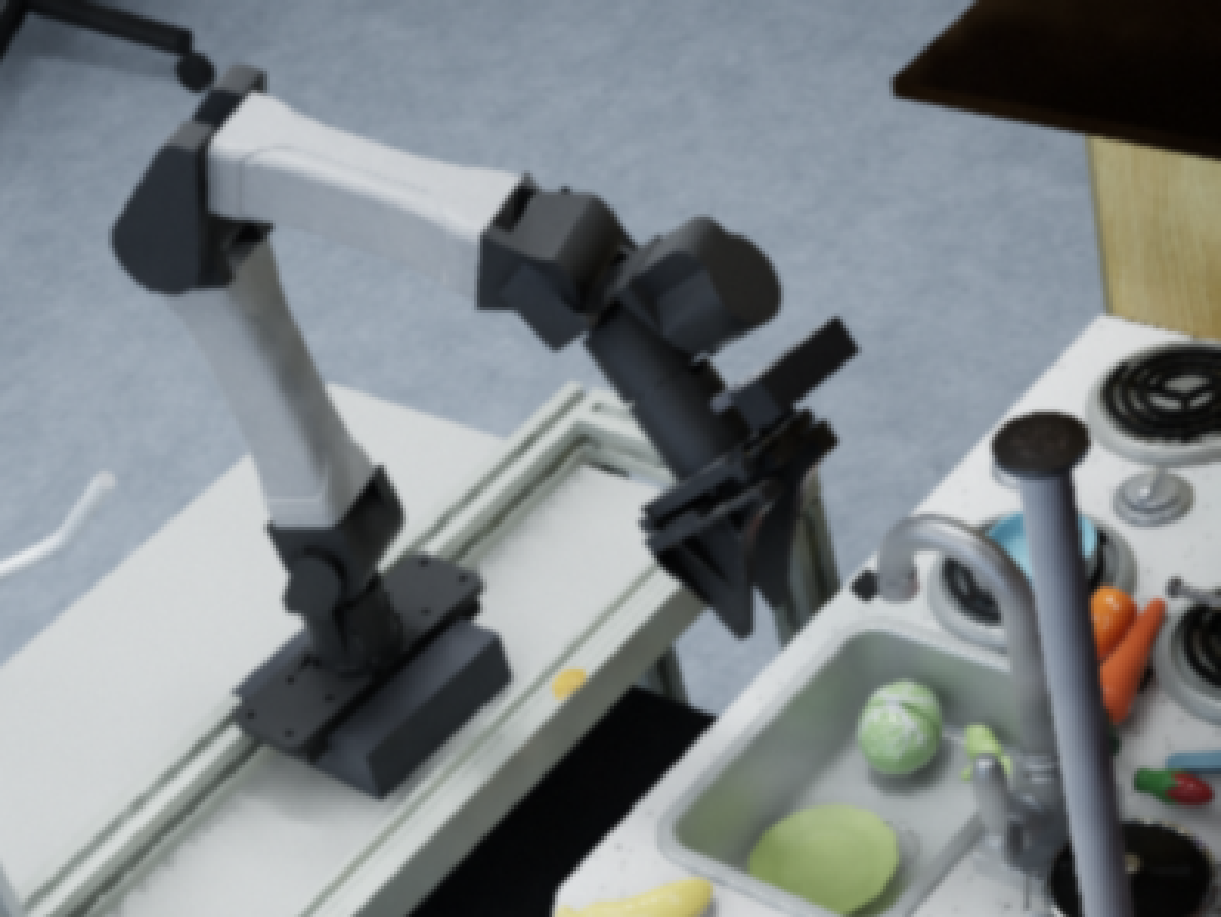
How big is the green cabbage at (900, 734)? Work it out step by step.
Real size ≈ 6.2 cm
Opposite edges: (900, 681), (900, 773)
Apparent size = 773 − 681 = 92 px
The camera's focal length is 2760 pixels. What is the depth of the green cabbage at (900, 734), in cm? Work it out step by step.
Depth = focal length × real size / apparent size = 2760 × 6.2 / 92 = 186.0 cm
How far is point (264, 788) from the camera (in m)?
1.950
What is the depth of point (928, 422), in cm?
292.3
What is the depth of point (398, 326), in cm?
332.5
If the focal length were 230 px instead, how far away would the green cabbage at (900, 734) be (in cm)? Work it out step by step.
Depth = focal length × real size / apparent size = 230 × 6.2 / 92 = 15.5 cm
